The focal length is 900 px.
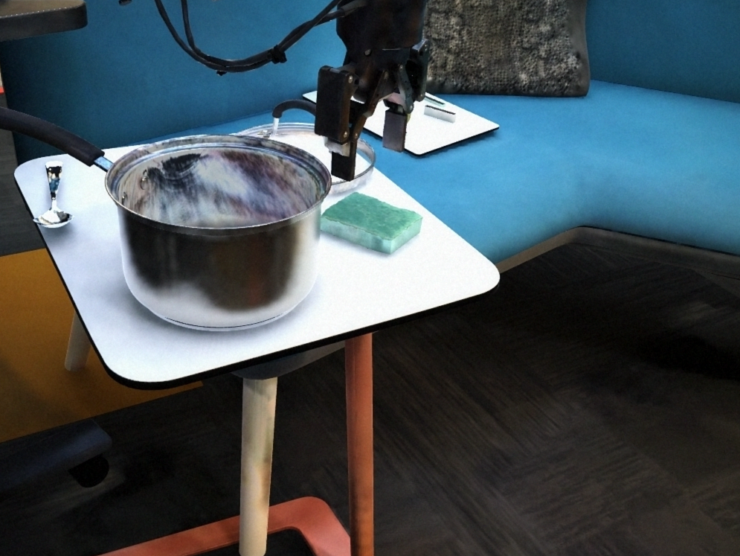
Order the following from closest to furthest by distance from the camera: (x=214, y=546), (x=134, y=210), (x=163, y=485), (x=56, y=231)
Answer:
(x=134, y=210) → (x=56, y=231) → (x=214, y=546) → (x=163, y=485)

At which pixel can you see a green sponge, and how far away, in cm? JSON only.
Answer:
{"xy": [372, 225], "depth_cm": 84.0}

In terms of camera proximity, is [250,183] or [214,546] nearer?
[250,183]

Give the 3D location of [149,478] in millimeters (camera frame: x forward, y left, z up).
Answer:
(1430, 348, -318)

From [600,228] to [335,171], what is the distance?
2.581 ft

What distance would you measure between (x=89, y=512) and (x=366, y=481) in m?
0.489

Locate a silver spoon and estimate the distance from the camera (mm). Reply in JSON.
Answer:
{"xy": [58, 216], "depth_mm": 846}

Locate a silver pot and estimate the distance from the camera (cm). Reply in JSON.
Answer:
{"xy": [196, 225], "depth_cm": 81.8}

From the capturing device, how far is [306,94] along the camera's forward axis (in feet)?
5.303

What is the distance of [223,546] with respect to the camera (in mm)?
1321

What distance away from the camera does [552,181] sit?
1446 mm

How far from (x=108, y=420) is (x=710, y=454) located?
41.03 inches

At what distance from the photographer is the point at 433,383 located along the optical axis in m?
1.692

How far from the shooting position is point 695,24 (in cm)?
176.4

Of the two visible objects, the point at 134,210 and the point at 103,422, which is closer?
the point at 134,210

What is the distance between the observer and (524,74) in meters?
1.707

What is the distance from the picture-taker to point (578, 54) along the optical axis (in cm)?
171.8

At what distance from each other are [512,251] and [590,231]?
190 millimetres

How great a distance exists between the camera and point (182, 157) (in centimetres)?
77.9

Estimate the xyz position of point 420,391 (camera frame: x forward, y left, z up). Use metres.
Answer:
(1.670, -0.094, -0.209)
